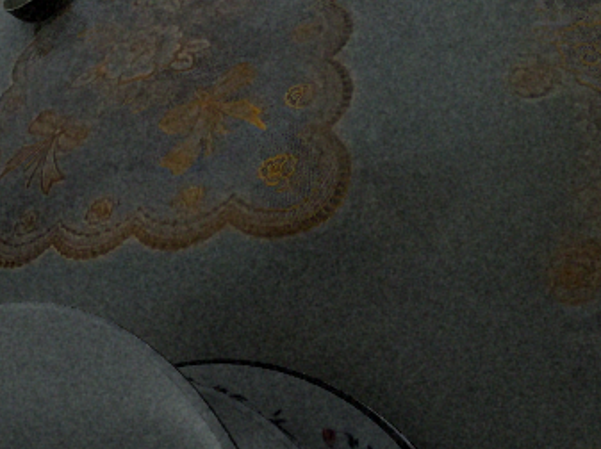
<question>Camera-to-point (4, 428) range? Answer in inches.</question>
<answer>~5.5 in.</answer>
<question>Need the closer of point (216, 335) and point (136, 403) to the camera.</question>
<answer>Point (136, 403).</answer>
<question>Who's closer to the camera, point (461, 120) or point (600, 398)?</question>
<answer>Point (600, 398).</answer>
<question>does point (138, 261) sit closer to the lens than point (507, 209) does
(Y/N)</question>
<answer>N.</answer>
